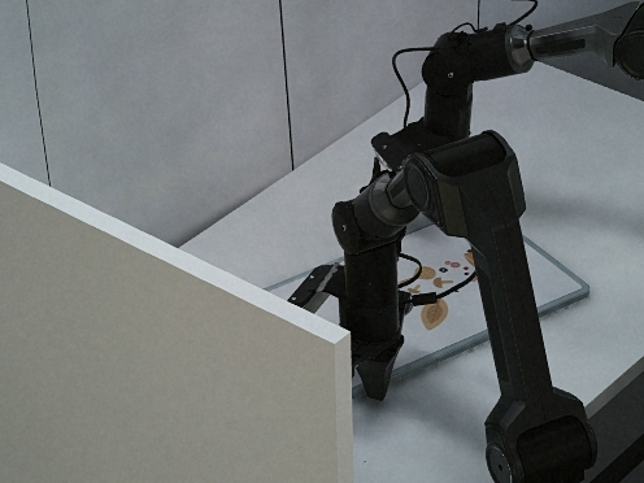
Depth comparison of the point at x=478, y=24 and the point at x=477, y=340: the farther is the point at x=478, y=24.
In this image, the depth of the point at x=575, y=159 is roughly three hundred seven centimetres.
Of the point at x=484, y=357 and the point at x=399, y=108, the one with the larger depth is the point at x=399, y=108.
